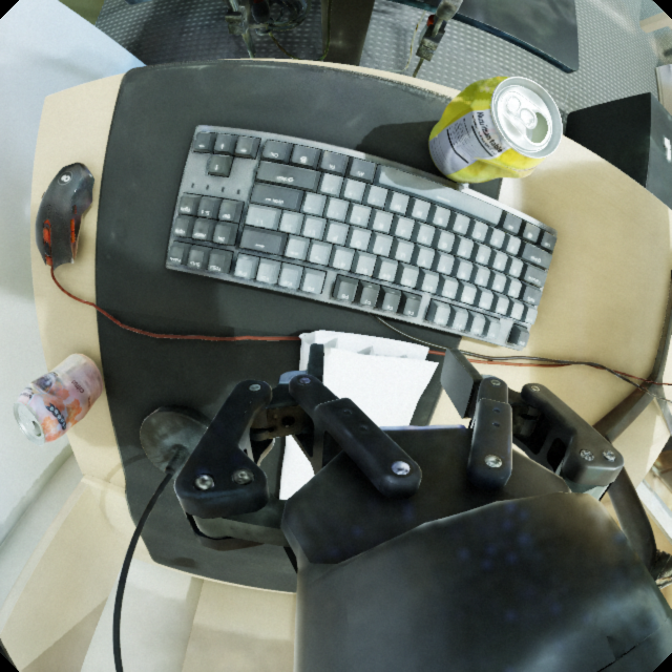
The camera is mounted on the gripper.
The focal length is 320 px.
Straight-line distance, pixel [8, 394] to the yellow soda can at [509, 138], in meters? roughly 0.969 meters
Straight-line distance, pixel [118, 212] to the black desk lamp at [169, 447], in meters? roughly 0.274 meters
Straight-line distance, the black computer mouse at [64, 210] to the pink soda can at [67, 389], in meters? roughly 0.191 meters
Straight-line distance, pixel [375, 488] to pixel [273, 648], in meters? roughly 0.617 meters
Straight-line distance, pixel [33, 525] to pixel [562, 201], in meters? roughly 1.199 meters
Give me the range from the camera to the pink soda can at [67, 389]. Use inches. 10.2 inches.
